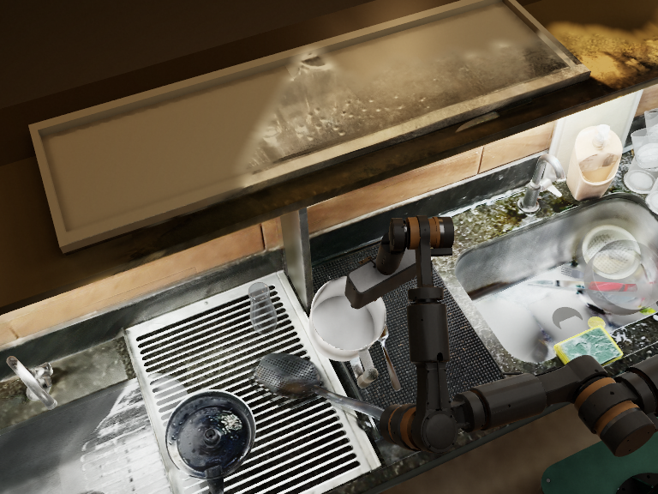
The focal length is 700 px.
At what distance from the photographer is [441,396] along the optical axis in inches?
41.51

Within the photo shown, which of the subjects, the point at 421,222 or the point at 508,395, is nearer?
the point at 421,222

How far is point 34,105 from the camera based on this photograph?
4.717 feet

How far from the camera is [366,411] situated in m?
1.44

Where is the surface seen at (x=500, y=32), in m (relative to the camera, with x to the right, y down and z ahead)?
(0.370, -0.462, 1.501)

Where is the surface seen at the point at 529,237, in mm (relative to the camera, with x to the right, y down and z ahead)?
(521, -23, 1816)

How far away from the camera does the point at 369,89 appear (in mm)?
1399

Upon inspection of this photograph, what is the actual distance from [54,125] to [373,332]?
29.53 inches

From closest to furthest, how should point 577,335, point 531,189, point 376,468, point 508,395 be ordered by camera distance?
point 508,395
point 376,468
point 577,335
point 531,189

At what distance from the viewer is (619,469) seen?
2.01m

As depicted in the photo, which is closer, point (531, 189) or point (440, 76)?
point (440, 76)

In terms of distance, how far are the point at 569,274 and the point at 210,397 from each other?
1.02 m

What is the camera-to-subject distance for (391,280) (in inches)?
48.12

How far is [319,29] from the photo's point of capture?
1.56m

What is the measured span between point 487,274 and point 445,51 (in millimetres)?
643

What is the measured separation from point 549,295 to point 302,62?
0.92 m

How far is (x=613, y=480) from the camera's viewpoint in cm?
199.5
